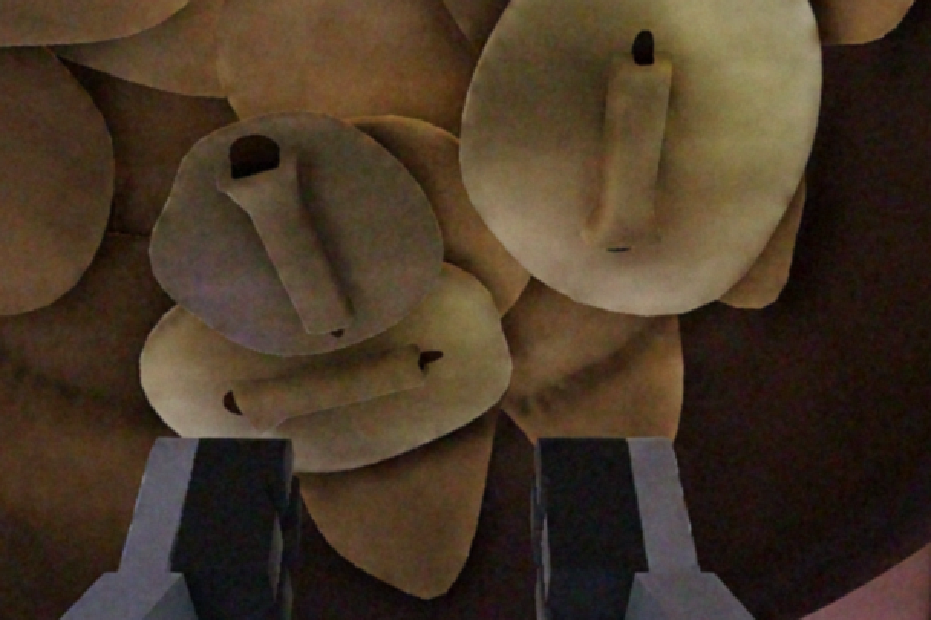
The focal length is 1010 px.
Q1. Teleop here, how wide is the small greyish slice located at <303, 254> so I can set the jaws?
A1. 2.1 inches.

